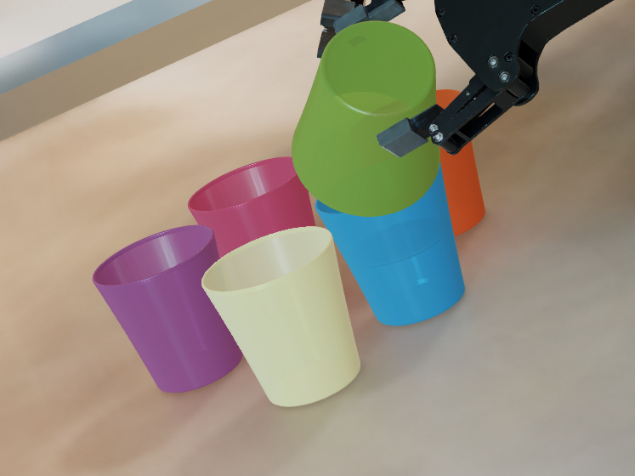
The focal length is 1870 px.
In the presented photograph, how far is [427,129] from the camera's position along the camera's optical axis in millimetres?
885

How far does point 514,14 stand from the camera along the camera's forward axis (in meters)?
0.873

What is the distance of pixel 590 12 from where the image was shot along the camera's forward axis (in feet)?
2.886

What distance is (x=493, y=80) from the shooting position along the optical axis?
87.0 centimetres

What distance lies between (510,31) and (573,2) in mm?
32

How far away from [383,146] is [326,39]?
265mm

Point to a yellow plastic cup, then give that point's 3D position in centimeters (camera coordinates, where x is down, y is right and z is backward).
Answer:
(284, 339), at (5.6, -1.8, -102.1)

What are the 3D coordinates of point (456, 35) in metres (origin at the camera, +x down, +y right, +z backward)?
(-0.096, 0.066, -0.886)

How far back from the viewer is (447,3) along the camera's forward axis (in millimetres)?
894

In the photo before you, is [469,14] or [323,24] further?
[323,24]

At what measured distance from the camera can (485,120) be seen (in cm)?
88.9

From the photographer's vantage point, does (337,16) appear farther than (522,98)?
Yes

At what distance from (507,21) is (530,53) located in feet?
0.079

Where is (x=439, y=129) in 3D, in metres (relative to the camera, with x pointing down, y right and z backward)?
(-0.051, 0.057, -0.882)

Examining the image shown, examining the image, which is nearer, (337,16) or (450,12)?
(450,12)

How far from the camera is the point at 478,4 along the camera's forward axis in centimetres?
88.5

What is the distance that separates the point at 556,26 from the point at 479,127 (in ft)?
0.195

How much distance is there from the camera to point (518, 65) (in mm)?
867
